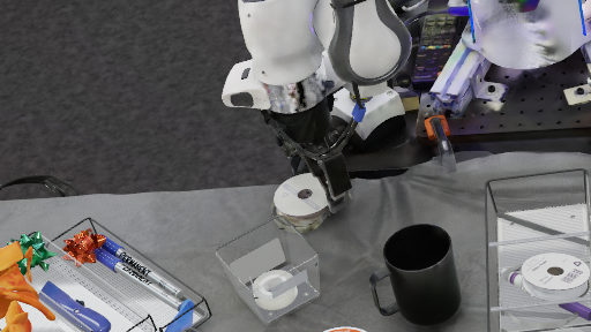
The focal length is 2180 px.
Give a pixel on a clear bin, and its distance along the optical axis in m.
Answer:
(269, 303), 2.665 m

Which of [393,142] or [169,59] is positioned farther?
[169,59]

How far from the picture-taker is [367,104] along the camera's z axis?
289.3 centimetres

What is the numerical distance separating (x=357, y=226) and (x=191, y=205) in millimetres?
241

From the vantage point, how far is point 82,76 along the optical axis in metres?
4.41

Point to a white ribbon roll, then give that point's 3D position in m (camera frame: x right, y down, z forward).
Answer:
(540, 272), at (0.293, 0.128, 2.613)

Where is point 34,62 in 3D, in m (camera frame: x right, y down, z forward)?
(-0.536, -0.212, 4.477)

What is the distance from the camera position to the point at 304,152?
2702 millimetres

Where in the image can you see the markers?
(165, 284)

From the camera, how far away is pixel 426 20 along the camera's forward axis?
3.05 m

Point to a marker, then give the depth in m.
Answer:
(121, 270), 2.797 m

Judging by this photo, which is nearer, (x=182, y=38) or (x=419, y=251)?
(x=419, y=251)

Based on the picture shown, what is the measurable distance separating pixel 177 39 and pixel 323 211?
1670 mm

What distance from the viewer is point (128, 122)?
425.8cm

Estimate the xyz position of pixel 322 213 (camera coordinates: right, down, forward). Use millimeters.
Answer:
(35, 62, 2817)

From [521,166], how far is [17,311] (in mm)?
668

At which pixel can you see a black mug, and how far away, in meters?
[429, 258], 2.652 meters

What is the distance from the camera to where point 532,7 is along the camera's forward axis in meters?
2.82

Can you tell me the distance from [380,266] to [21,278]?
44.5 cm

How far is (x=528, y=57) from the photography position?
9.391ft

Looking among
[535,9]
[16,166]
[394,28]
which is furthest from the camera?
[16,166]

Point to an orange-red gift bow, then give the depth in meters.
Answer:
[83, 253], 2.832 meters

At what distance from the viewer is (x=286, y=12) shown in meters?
2.62
